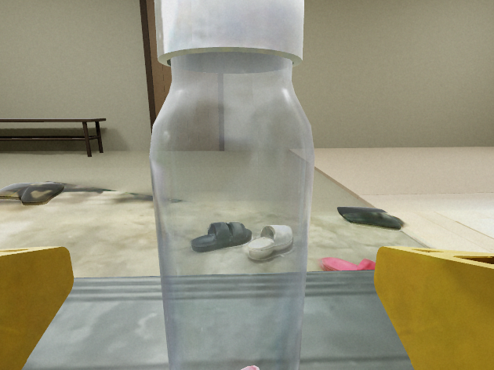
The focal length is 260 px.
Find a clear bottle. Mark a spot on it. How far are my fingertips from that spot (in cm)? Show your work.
Where the fingertips would meet: pixel (221, 264), depth ~ 8.1 cm
Clear bottle: pixel (221, 247), depth ~ 5.7 cm
Ahead = object depth - fingertip depth = 5.7 - 8.1 = -2.4 cm
Right of the fingertips ~ 0.2 cm
Down from the fingertips ~ -1.1 cm
Distance = sqrt(ahead**2 + right**2 + down**2) = sqrt((-2.4)**2 + 0.2**2 + (-1.1)**2) = 2.6 cm
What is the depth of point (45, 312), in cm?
7.2
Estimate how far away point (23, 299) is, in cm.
6.5
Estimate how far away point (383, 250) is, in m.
0.077
